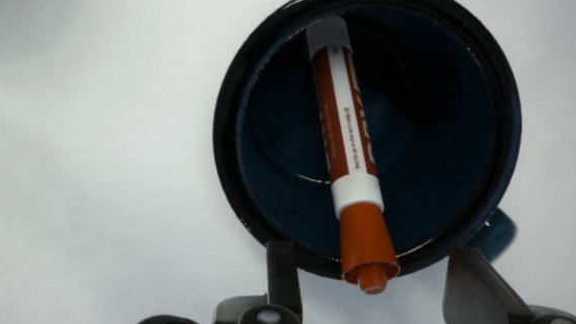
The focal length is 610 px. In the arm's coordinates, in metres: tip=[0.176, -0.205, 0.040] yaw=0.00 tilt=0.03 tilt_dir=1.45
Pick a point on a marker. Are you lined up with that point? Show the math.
Marker: pixel (349, 113)
Where the gripper would land: (345, 234)
Offset right in the image ≈ 0.005 m
Offset up in the image ≈ 0.035 m
Image right, in the arm's axes = (cos(yaw), sin(yaw)) = (cos(0.00), sin(0.00)) = (1.000, 0.000)
Image up, in the arm's axes = (-sin(yaw), cos(yaw)) = (0.000, 1.000)
Move = offset right × image right + offset up × image up = 0.005 × (1.000, 0.000) + 0.035 × (0.000, 1.000) = (0.005, 0.035) m
Target = tip + move = (0.176, -0.205) + (0.005, 0.035) = (0.181, -0.170) m
Distance to move = √(0.005² + 0.035²) = 0.035 m
Lined up (within 0.02 m)? 0.035 ≥ 0.02, so no
